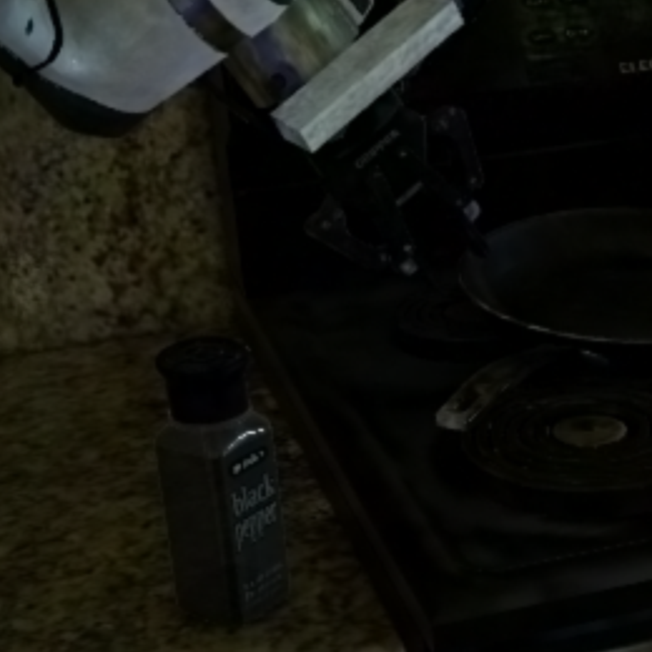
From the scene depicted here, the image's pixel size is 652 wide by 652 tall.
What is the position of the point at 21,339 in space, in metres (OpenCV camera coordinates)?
(-0.269, 0.013, 1.470)

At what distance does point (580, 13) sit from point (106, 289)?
48.4 cm

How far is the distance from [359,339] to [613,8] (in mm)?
370

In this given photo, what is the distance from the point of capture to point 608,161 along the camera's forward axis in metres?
1.453

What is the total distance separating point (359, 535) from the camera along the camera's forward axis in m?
1.054

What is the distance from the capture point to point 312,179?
1401 millimetres

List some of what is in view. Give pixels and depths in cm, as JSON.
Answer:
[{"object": "frying pan", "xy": [542, 267], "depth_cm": 134.1}, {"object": "pepper container", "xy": [224, 437], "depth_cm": 95.6}]

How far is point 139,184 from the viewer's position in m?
1.448

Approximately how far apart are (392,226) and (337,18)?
14.7 centimetres

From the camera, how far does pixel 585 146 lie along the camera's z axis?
144.3 cm

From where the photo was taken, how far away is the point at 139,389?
1.373 metres

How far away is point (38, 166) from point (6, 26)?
54.3 centimetres

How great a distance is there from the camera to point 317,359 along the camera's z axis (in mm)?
1257

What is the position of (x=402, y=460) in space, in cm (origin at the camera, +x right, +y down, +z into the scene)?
(5.2, 9.1, 109.3)

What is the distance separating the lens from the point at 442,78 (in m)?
1.372
